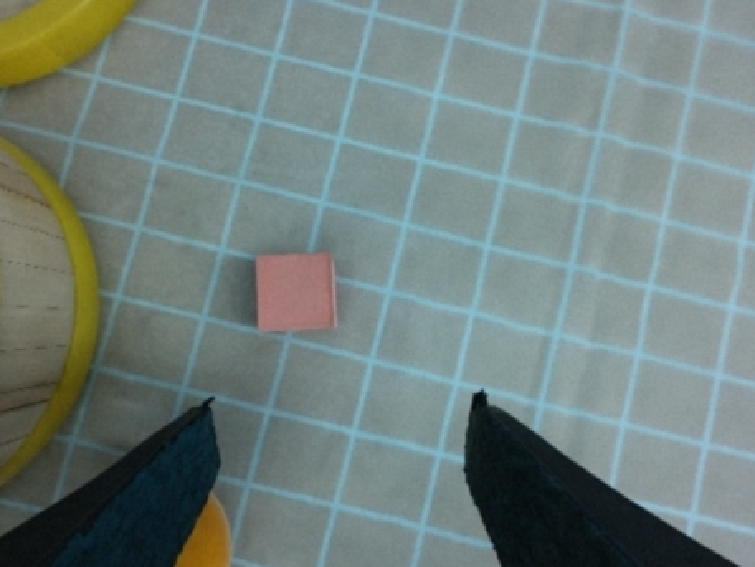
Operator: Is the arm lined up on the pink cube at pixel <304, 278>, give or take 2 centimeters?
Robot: No.
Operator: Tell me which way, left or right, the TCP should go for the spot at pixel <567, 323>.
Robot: Right.
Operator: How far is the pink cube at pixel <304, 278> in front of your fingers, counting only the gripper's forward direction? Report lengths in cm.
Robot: 7 centimeters.
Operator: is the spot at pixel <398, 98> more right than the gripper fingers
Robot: Yes.
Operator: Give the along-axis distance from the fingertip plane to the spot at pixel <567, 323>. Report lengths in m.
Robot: 0.09 meters.
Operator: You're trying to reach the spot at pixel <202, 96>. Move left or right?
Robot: Left.
